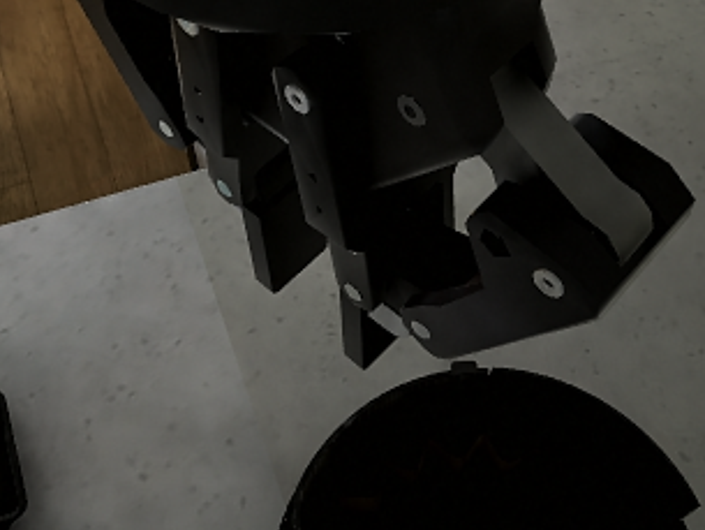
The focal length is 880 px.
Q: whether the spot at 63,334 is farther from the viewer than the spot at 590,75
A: Nope.
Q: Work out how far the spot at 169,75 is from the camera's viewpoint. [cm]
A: The camera is separated from the spot at 169,75 by 20.0 centimetres.
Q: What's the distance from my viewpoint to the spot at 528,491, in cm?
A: The spot at 528,491 lies at roughly 33.7 centimetres from the camera.
